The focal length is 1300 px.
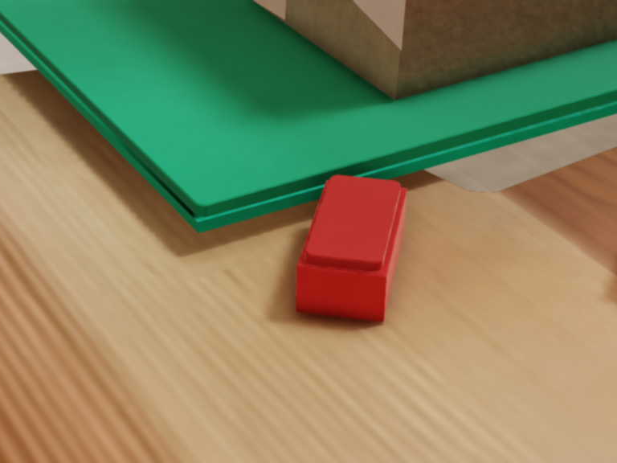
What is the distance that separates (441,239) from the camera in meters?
0.249

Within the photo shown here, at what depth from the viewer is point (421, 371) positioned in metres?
0.214

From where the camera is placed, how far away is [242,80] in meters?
0.286

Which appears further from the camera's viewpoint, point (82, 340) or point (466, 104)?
point (466, 104)

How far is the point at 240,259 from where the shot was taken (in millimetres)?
242

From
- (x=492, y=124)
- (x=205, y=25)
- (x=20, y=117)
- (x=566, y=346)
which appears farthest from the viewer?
(x=205, y=25)

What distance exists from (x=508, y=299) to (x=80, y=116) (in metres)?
0.112

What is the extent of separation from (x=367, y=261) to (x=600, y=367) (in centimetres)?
4.2

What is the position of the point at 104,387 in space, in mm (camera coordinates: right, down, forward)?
(-33, 25, 209)

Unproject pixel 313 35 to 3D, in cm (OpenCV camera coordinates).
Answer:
(0.1, -4.5, 30.2)

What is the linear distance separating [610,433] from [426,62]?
4.09 inches

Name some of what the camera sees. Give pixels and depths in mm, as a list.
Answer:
- green board (265, 104): 276 mm
- red toy brick (357, 280): 221 mm

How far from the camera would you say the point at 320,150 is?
25.9 cm

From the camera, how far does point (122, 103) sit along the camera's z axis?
0.276m

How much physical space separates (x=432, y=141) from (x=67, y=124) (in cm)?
8.3

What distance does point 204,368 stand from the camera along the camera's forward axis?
0.213m

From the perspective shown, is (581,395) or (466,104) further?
(466,104)

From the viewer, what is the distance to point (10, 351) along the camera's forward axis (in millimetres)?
216
